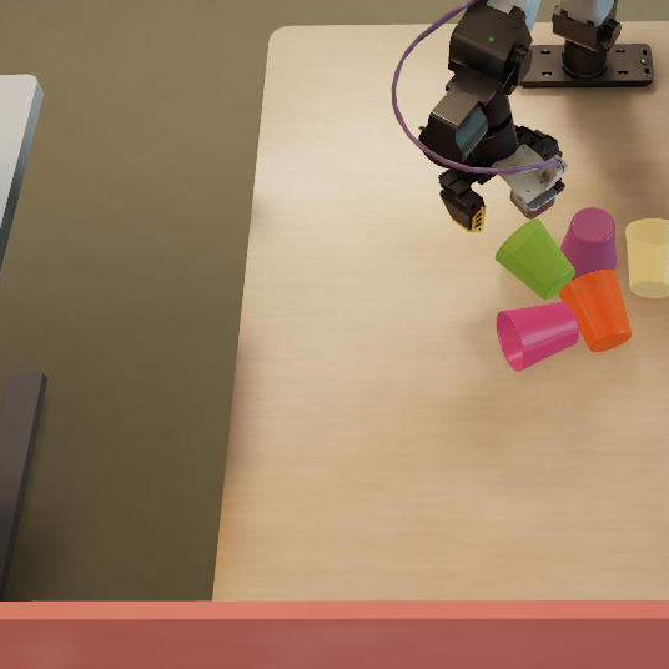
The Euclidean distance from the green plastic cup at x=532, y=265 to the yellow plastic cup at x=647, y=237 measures 15 cm.
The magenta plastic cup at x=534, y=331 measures 6 cm across.
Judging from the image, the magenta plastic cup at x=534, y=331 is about 11 cm long.
